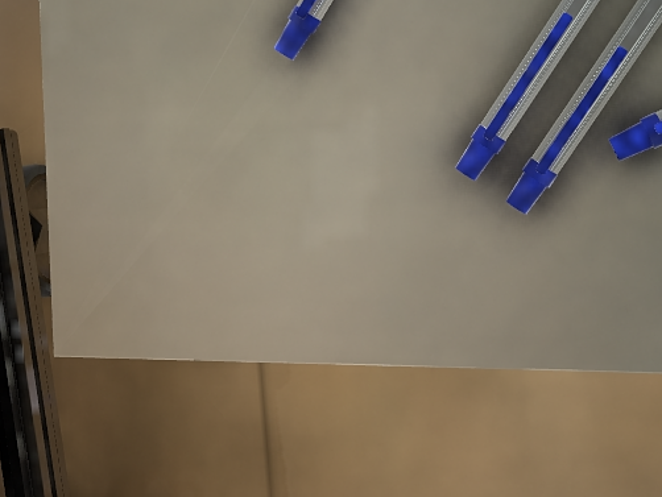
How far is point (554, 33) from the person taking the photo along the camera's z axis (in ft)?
0.827

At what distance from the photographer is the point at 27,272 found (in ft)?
2.881

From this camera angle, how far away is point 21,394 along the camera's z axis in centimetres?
86.4

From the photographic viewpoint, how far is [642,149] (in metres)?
0.253

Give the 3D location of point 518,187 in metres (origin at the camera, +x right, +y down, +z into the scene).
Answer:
(0.049, -0.016, 0.261)

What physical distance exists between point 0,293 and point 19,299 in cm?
2.1

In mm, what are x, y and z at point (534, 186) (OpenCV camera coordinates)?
(53, -16, 259)

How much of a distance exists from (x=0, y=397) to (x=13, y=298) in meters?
0.088

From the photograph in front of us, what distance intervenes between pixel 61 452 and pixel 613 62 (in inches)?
29.78

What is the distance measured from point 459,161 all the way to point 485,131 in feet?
0.039

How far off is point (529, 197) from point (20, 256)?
69.3 centimetres

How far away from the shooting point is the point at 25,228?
0.884m

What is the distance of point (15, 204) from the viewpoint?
87.2 centimetres

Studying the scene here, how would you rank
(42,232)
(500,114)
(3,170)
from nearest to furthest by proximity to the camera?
(500,114) → (3,170) → (42,232)

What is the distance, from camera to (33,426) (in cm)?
86.4

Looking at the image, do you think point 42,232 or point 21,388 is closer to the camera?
point 21,388

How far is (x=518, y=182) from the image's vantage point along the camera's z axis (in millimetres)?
262

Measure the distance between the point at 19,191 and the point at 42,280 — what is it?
0.561 ft

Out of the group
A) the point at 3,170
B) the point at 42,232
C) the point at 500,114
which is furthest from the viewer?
the point at 42,232

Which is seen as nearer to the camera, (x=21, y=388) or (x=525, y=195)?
(x=525, y=195)

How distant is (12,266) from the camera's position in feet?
2.813

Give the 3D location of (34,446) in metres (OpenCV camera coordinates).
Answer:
(-0.254, 0.170, 0.865)

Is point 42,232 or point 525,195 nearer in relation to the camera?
point 525,195
